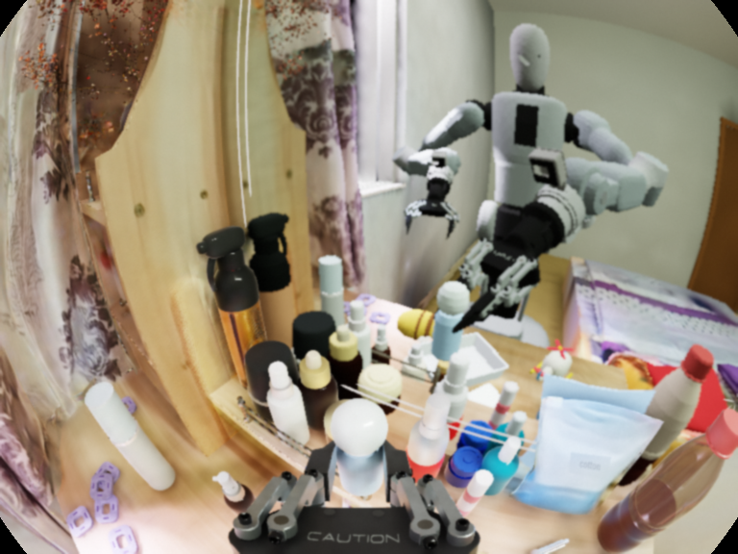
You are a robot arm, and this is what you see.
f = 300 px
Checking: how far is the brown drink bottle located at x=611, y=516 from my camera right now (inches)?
5.8
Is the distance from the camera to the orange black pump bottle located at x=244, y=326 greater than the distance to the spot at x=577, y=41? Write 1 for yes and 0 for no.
1
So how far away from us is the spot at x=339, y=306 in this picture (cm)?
27.2
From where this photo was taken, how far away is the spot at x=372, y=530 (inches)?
3.4
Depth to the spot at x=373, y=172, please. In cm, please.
20.6
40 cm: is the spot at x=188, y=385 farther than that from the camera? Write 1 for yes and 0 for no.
0
